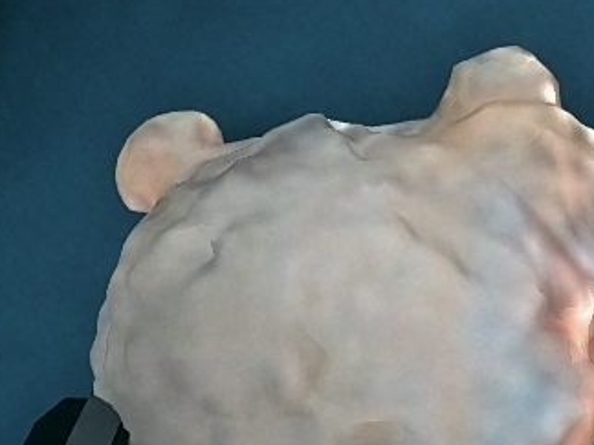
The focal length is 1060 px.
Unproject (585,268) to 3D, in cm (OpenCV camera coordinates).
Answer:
(3.4, 0.5, 12.2)

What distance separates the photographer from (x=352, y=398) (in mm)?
113

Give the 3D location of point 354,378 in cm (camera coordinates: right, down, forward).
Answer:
(0.6, 1.6, 11.4)

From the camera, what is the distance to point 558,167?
12.6cm

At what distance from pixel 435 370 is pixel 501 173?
2.6cm

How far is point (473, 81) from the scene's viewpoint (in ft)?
0.436

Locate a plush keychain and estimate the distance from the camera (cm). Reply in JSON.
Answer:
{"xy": [439, 379], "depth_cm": 11.3}

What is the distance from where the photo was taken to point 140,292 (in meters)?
0.123

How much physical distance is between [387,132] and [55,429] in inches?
2.17

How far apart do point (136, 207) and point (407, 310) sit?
0.154ft

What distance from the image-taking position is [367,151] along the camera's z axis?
5.22 inches

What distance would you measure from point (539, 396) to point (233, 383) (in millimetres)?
33

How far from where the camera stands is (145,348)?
0.394 ft

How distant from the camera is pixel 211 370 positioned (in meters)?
0.116

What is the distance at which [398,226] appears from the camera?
118mm
